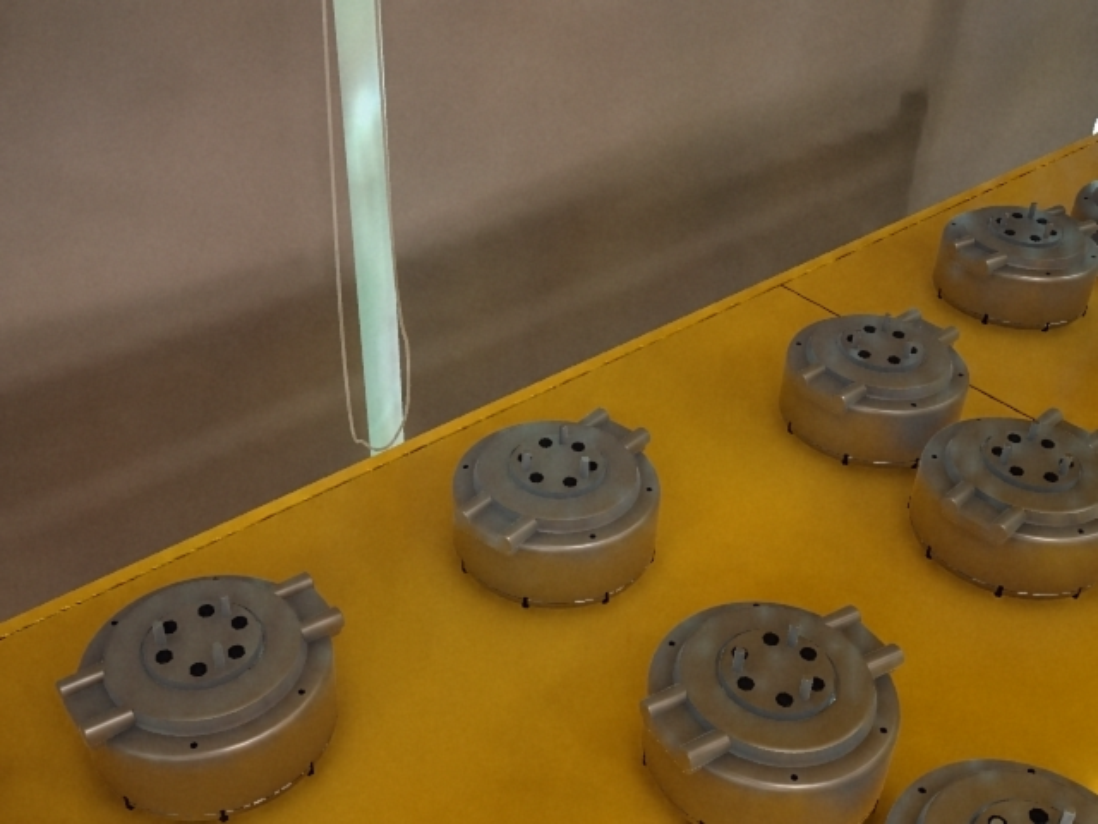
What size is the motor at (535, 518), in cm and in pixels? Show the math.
Real size ≈ 9.4 cm
Edges: (453, 535), (660, 494)
Size in pixels = √((660 - 453)² + (535 - 494)²) = 211 px
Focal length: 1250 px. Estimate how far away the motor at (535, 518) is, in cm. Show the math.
Distance = focal length · real size / size in pixels = 1250 · 9.4 / 211 = 55.7 cm
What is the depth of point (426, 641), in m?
0.534
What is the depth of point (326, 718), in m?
0.475
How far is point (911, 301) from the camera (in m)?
0.783
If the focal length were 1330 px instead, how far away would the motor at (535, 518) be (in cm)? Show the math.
Distance = focal length · real size / size in pixels = 1330 · 9.4 / 211 = 59.3 cm
